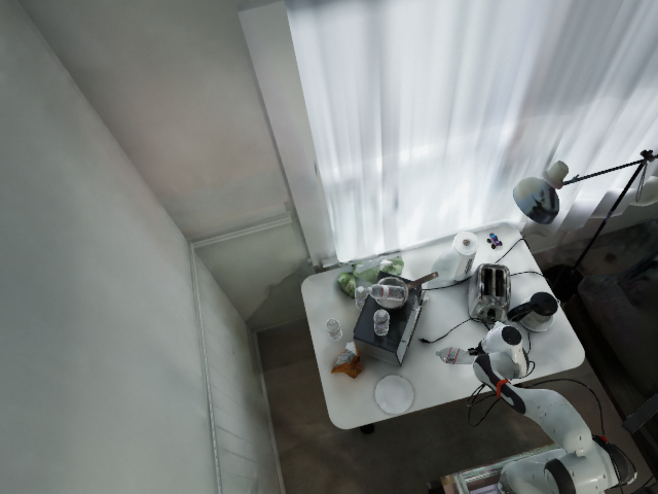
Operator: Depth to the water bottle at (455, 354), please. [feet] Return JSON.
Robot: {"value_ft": 6.9}
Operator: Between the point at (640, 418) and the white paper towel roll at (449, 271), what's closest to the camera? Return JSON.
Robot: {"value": "point at (640, 418)"}
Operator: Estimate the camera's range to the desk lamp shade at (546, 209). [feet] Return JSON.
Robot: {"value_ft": 6.0}
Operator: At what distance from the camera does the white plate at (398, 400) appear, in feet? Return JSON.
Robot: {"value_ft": 6.8}
